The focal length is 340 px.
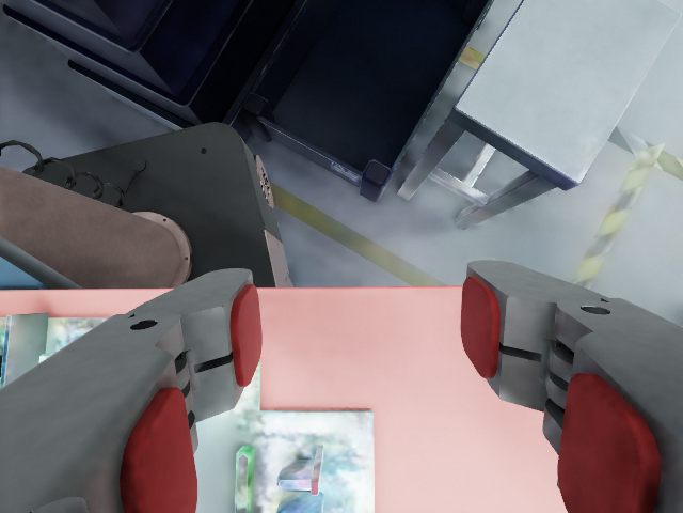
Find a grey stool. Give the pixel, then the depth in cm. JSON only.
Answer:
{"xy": [584, 50], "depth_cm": 52.0}

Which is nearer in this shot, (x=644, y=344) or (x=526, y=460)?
(x=644, y=344)

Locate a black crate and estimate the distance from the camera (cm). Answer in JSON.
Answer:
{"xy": [158, 62], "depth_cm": 55.7}

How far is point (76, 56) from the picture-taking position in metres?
0.745

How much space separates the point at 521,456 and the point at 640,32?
677mm

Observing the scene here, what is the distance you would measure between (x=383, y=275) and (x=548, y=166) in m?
0.480

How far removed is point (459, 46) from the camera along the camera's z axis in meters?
0.963

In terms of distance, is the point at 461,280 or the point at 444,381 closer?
the point at 444,381

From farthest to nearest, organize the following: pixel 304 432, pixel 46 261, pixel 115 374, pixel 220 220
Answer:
pixel 220 220 > pixel 46 261 > pixel 304 432 > pixel 115 374

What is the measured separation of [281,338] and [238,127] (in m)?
0.808

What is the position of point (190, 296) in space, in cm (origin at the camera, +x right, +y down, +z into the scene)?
(-4.8, 1.3, 10.7)

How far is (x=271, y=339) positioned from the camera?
0.619 ft

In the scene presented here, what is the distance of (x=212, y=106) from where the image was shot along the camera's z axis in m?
0.741

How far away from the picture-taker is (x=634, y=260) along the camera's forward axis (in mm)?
900

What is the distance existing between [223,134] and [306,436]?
0.659m

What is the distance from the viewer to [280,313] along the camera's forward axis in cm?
19.0

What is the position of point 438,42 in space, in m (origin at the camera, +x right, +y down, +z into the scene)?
(0.277, -0.613, 0.965)

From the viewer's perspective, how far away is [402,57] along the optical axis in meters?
0.961

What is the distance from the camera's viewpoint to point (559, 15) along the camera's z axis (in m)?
0.526
